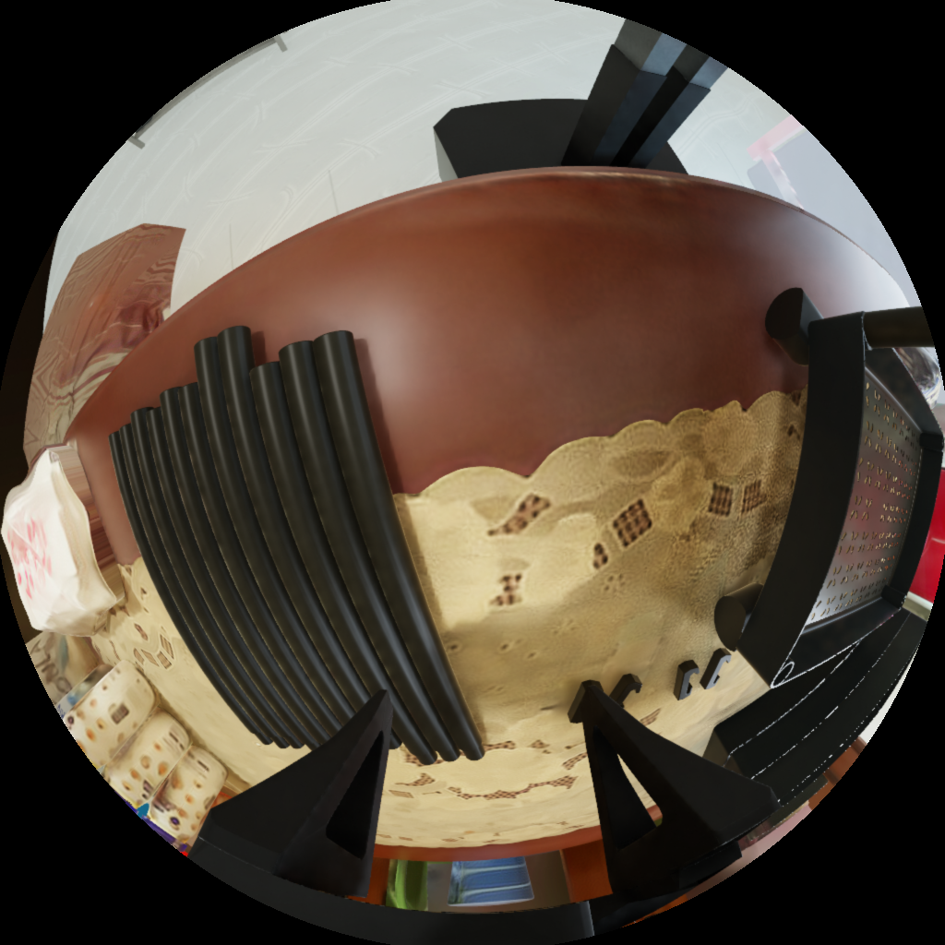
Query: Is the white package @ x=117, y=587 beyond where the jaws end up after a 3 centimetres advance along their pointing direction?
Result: Yes
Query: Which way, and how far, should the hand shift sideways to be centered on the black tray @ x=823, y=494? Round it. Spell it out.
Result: Fifteen centimetres right
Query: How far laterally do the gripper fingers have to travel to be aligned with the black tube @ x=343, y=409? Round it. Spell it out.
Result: Five centimetres left
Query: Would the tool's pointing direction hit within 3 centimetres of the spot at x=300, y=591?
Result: No
